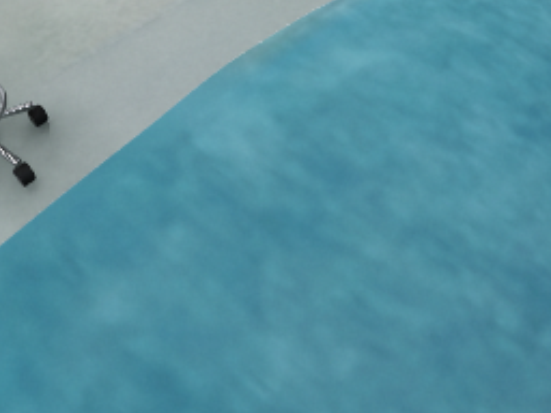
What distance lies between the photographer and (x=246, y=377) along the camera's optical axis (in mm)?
189

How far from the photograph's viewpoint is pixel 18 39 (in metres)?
1.466

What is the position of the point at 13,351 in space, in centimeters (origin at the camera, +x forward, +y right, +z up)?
(19.0, -10.1, -5.5)

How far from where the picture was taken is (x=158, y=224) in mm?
226

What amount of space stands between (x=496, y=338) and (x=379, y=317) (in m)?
0.048

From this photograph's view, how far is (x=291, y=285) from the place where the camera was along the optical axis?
21.1 centimetres

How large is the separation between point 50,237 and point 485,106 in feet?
0.737

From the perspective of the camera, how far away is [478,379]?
0.621 ft

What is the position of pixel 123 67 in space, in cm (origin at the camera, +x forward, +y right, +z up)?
(137.6, -39.5, 36.8)

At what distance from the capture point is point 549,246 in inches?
8.85

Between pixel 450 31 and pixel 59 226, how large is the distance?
24.9cm

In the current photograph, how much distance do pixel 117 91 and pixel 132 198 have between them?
1.173 meters

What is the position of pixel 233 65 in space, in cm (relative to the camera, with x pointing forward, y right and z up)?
(28.7, -2.2, 7.5)

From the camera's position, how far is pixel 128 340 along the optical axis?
0.640ft

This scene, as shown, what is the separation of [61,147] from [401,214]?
1.131 m

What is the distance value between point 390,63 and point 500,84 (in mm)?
64

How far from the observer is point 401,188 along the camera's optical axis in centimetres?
24.1

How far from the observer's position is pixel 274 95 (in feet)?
0.897
